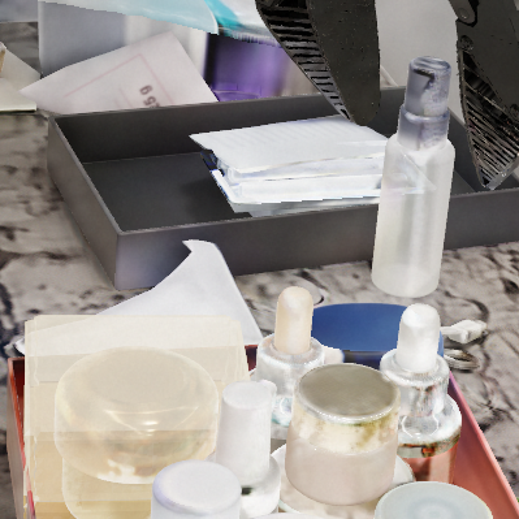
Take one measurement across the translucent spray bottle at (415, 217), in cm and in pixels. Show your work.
Actual size ≈ 2.9 cm
Edge pixels: (378, 213), (446, 221)
Size in the image = sqrt((446 - 378)^2 + (221 - 213)^2) = 68 px
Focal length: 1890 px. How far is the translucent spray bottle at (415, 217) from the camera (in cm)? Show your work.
Distance from the camera = focal length * actual size / size in the image = 1890 * 2.9 / 68 = 80.6 cm
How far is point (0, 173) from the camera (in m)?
0.871
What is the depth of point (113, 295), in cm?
78.6
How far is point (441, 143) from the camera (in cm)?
78.3
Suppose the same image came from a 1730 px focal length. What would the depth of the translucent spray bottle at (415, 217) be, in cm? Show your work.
Distance from the camera = focal length * actual size / size in the image = 1730 * 2.9 / 68 = 73.8 cm
